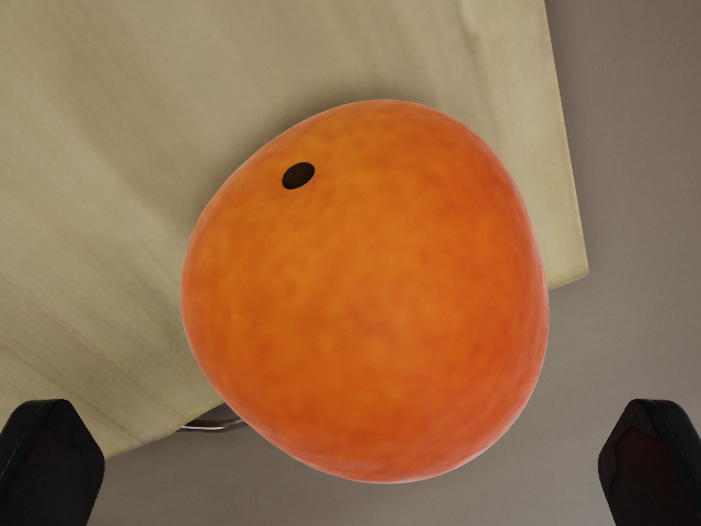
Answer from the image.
### Let me know whether point (x=313, y=376) is farther from the camera than 7in. (Y/N)
N

### Under 20in from the camera, point (x=383, y=484)? (Y/N)
Y

### What's the distance to the orange seen at (x=413, y=307) from the camera position? (in inches) Tell me briefly.
The orange seen at (x=413, y=307) sits 3in from the camera.

### camera distance: point (x=539, y=341) less than point (x=605, y=158)? (Y/N)
Y

### What is the distance between the camera and point (x=182, y=68)? (in inches) Tell me briefly.
Point (x=182, y=68) is at a depth of 5in.

